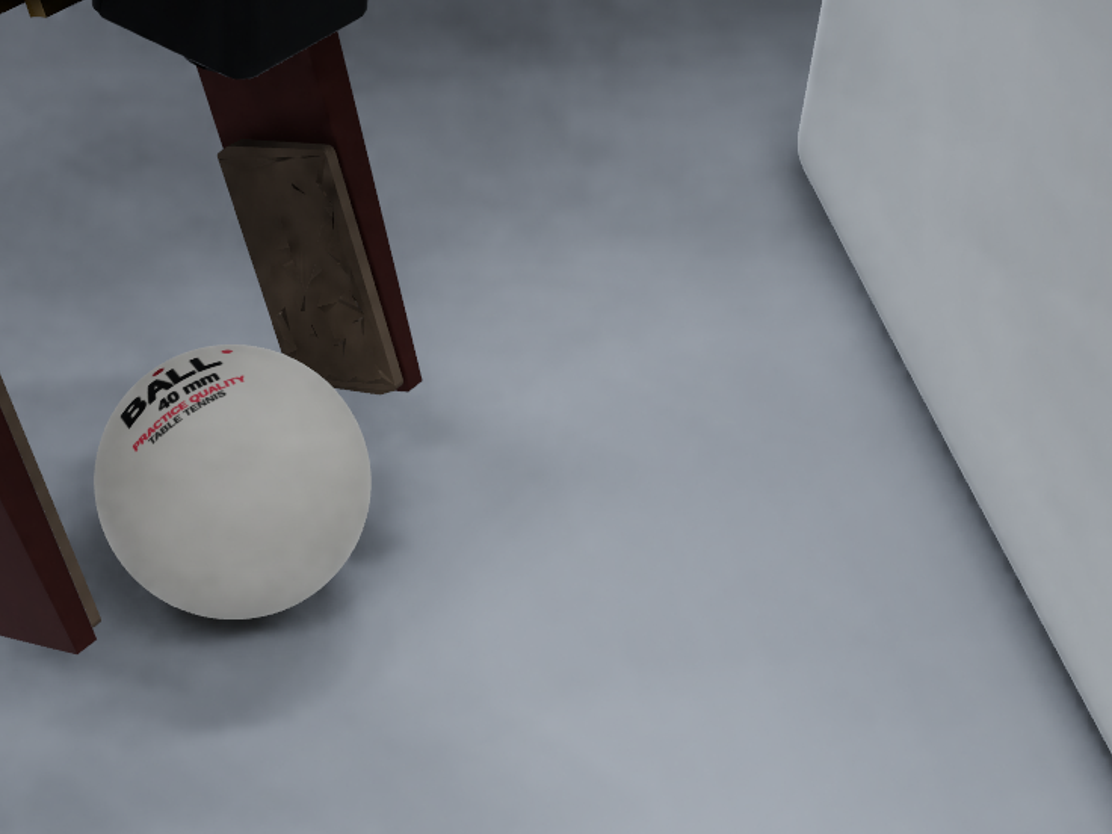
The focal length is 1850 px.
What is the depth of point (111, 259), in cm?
34.0
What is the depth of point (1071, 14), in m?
0.270
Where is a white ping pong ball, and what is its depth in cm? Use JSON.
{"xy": [218, 472], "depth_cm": 24.9}
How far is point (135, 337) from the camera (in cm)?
32.4
